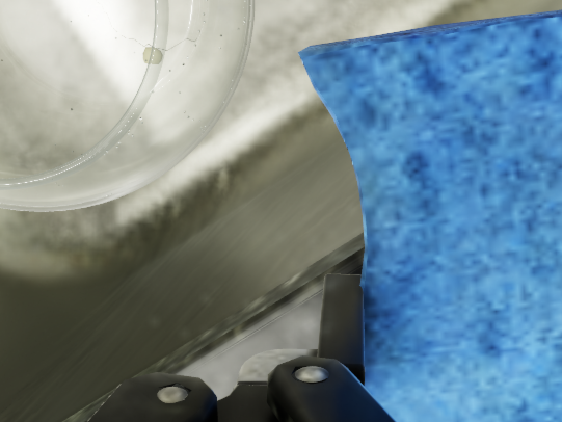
The z-distance from the camera to the spot at pixel <345, 90> is 146 mm.
From where the picture was taken, the spot at pixel <474, 66> is about 142 mm away.
The camera sees the spot at pixel <335, 312> at a depth of 146 mm.
The depth at the spot at pixel <428, 32> is 146 mm.
